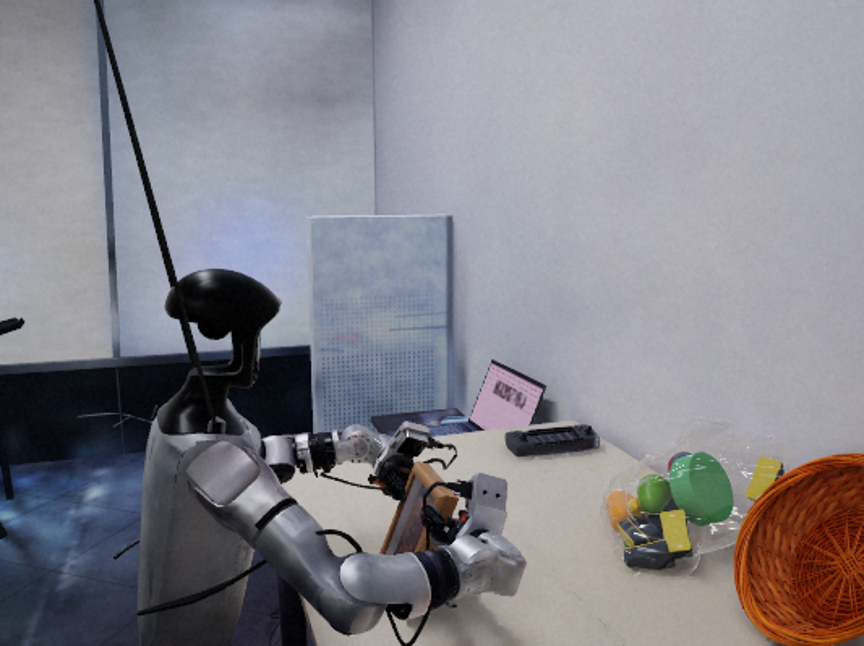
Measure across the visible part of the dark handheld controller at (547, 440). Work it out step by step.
Physical size ≈ 22.6 cm
Edges: (506, 445), (599, 435)
Apparent size = √((599 − 506)² + (445 − 435)²) = 94 px
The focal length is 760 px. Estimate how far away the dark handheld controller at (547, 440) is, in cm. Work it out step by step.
Distance from the camera = focal length × physical size / apparent size = 760 × 22.6 / 94 = 182.7 cm
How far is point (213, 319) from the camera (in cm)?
92.1
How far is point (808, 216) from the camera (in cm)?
122.8
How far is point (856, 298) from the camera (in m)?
1.15
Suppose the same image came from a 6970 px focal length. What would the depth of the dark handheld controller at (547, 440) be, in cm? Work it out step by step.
Distance from the camera = focal length × physical size / apparent size = 6970 × 22.6 / 94 = 1675.8 cm
